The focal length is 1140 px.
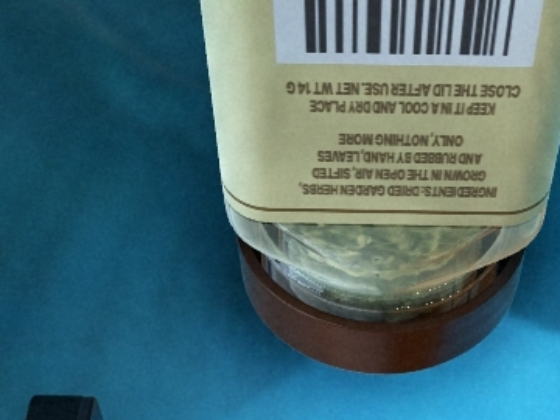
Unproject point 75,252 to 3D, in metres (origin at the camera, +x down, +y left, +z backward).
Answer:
(0.007, 0.032, -0.183)

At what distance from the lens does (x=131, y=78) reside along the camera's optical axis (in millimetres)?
189

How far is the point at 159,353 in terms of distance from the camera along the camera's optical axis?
0.19 m

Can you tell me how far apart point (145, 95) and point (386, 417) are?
0.221ft

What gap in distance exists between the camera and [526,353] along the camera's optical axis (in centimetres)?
18.8

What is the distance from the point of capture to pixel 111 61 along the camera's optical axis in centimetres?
18.7

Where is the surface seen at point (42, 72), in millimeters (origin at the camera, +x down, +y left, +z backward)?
(-22, 37, -180)

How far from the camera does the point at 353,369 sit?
6.62 inches

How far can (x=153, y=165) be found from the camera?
19.2 centimetres

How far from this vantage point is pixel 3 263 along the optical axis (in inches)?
6.92

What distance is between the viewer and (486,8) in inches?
4.61

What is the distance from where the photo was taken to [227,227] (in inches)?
7.71

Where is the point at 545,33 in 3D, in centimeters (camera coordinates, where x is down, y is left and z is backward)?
(-1.9, -2.8, -11.9)
